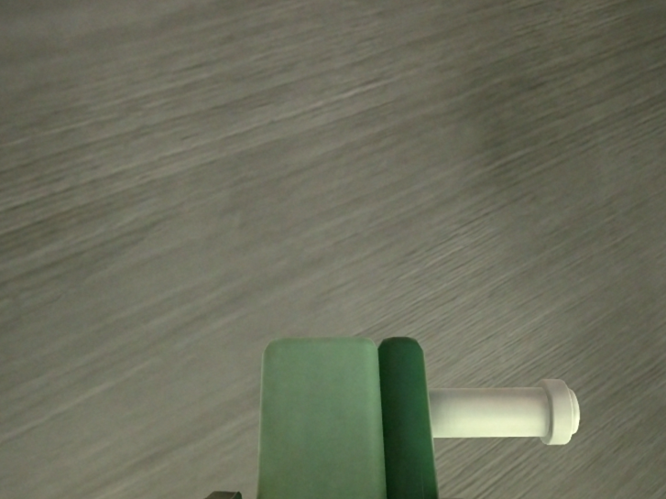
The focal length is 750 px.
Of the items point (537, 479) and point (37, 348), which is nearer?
point (37, 348)

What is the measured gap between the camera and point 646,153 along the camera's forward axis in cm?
40.9

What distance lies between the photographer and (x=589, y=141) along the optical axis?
0.381 meters

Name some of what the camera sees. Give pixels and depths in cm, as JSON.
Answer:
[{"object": "green block", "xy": [358, 395], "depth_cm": 12.5}]

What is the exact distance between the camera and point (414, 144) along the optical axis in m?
0.317

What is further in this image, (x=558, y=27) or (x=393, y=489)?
(x=558, y=27)

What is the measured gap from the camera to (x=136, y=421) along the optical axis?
0.262 meters

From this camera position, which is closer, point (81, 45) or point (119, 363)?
point (81, 45)

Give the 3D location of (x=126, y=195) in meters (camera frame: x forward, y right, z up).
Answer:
(0.250, -0.069, 0.018)

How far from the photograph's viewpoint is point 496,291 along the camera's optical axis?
1.170ft

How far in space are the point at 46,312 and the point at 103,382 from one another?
3.2 cm

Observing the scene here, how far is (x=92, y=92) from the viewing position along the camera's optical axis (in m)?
0.239

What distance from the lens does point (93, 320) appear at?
0.249 meters

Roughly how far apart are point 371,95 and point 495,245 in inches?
3.92

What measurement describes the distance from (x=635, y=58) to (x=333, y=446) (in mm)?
342

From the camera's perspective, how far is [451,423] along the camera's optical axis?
0.136 m

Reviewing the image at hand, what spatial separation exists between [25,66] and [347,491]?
0.173 metres

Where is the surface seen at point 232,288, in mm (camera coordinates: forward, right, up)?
(277, -37, -15)
